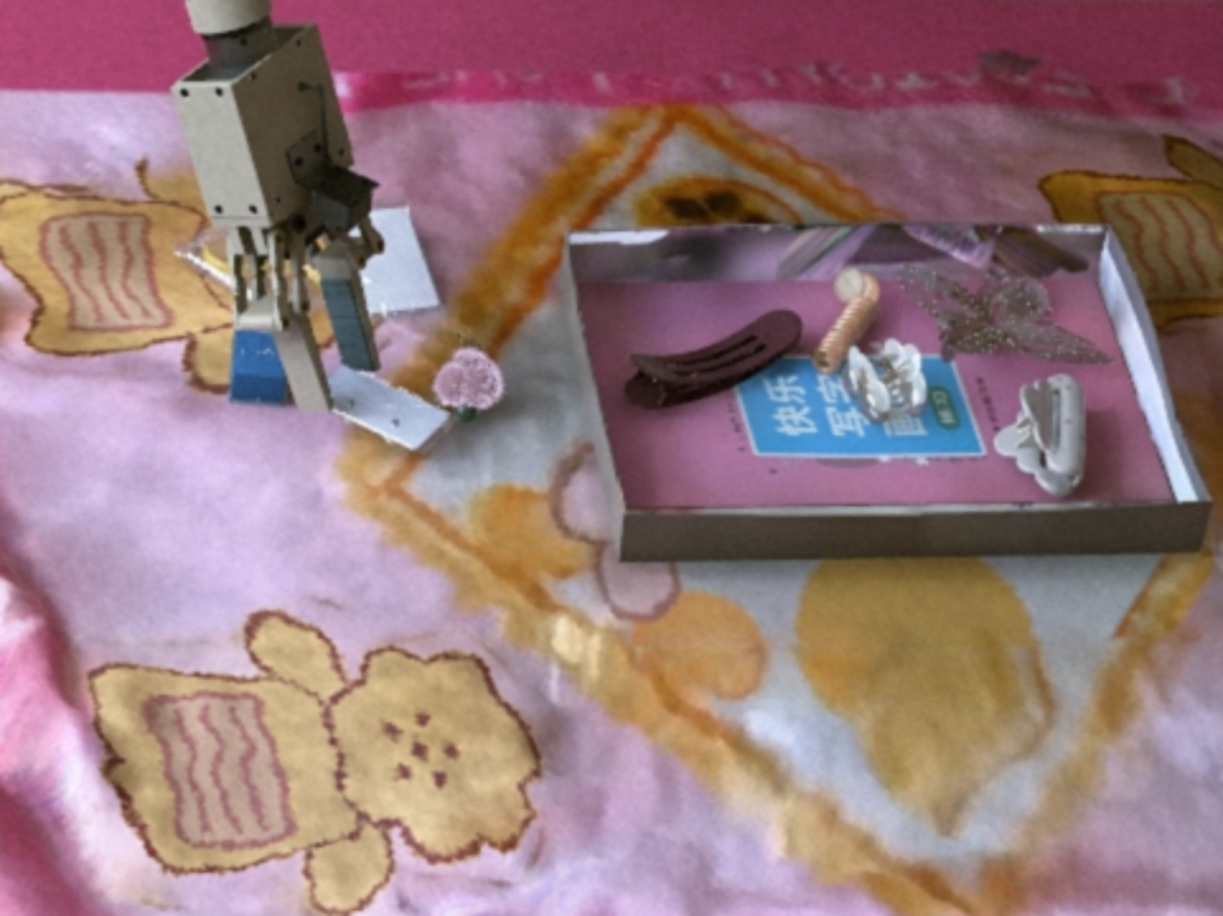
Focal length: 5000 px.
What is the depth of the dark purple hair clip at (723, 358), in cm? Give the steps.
Actual size ≈ 10.6 cm
Endpoints: (623, 390), (800, 335)
Size in the image = √((800 - 623)² + (390 - 335)²) = 185 px
Depth = focal length · actual size / size in the image = 5000 · 10.6 / 185 = 286.5 cm
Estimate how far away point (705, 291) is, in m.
2.77
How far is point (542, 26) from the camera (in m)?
2.97
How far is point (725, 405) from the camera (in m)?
2.70
